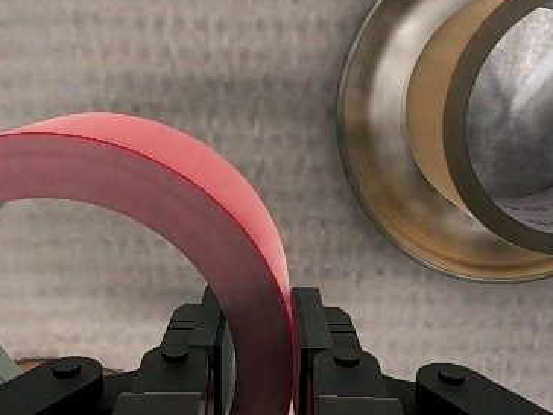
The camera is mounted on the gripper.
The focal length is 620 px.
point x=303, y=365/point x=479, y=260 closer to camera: point x=303, y=365
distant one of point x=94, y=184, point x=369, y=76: point x=369, y=76
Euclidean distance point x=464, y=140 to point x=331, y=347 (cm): 10.2
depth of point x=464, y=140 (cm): 19.7
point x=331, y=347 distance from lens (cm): 12.1
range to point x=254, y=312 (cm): 12.9
